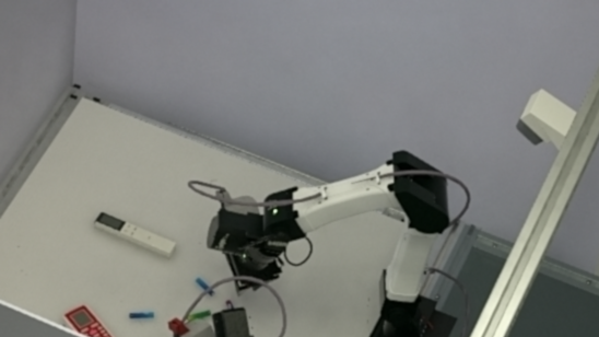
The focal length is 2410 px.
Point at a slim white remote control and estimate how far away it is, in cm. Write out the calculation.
Pixel: (166, 245)
Endpoints: (96, 219), (174, 249)
Apparent size = sqrt((174 - 96)^2 + (249 - 219)^2) = 84 px
True size: about 15.4 cm
Distance from the camera = focal length * true size / apparent size = 2410 * 15.4 / 84 = 441.8 cm
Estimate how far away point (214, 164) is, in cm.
450.9
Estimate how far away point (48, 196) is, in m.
4.41
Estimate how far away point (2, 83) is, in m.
4.22
